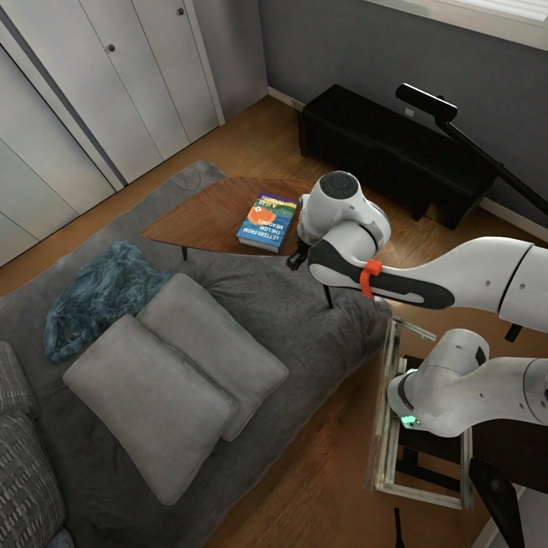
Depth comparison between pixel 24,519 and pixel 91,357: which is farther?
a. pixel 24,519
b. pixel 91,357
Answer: b. pixel 91,357
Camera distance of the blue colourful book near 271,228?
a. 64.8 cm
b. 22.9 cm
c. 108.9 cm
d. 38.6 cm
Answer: c. 108.9 cm
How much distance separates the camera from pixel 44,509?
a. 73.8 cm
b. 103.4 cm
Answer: b. 103.4 cm
